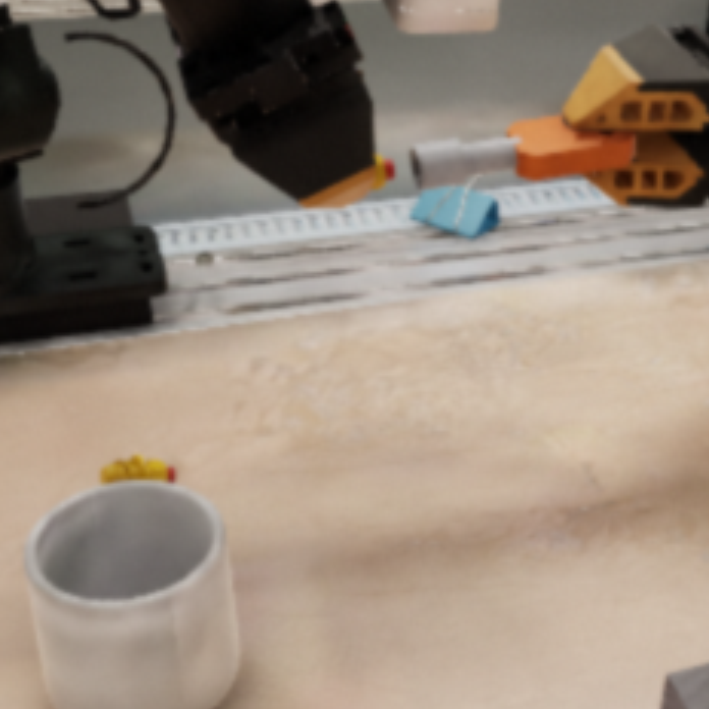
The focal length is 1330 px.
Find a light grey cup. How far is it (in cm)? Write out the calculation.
Pixel: (175, 646)
Edges: (33, 624), (231, 595)
Size in pixels = √((231 − 33)² + (624 − 595)²) = 200 px
True size ≈ 7.2 cm
Depth = focal length × true size ÷ size in pixels = 1330 × 7.2 ÷ 200 = 47.9 cm
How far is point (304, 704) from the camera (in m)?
0.538
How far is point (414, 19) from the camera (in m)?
0.524
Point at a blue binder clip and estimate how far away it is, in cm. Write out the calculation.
Pixel: (469, 221)
Edges: (421, 223), (497, 202)
Size in pixels = √((497 − 421)² + (223 − 202)²) = 79 px
True size ≈ 5.4 cm
Depth = focal length × true size ÷ size in pixels = 1330 × 5.4 ÷ 79 = 90.9 cm
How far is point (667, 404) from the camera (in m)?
0.729
